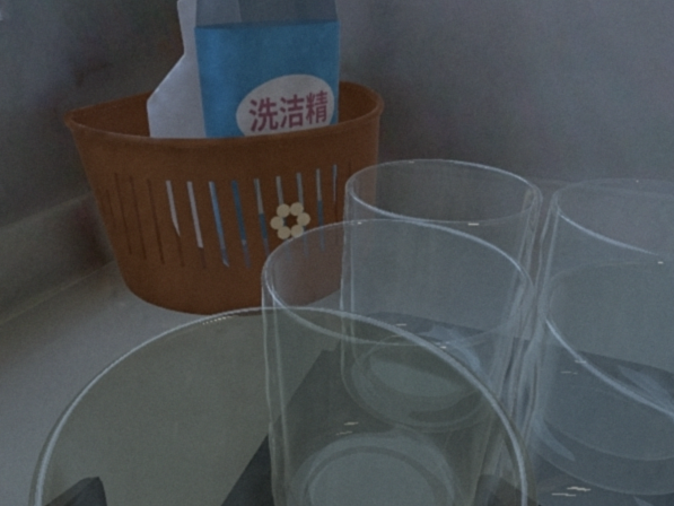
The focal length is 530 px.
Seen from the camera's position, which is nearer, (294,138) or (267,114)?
(294,138)

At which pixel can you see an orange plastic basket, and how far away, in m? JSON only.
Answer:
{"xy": [101, 134], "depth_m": 0.258}

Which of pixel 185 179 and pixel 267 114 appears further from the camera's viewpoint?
pixel 267 114

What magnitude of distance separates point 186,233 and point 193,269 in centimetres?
2.1

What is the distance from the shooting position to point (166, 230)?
0.268 m

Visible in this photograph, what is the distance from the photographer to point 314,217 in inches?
11.12

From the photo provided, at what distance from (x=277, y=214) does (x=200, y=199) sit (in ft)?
0.128

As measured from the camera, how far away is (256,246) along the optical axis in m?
0.273

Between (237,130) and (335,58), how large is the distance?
0.068 meters

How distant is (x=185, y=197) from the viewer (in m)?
0.258

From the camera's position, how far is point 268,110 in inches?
10.92

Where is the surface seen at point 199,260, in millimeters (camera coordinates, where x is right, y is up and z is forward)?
(-73, -3, 272)

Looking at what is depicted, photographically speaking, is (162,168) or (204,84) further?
(204,84)

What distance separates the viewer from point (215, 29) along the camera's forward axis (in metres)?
0.256

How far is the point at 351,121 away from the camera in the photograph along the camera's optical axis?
0.277 metres

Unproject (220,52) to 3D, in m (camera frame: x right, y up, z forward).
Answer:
(-0.059, 0.099, 0.260)

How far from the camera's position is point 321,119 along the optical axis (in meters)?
0.298
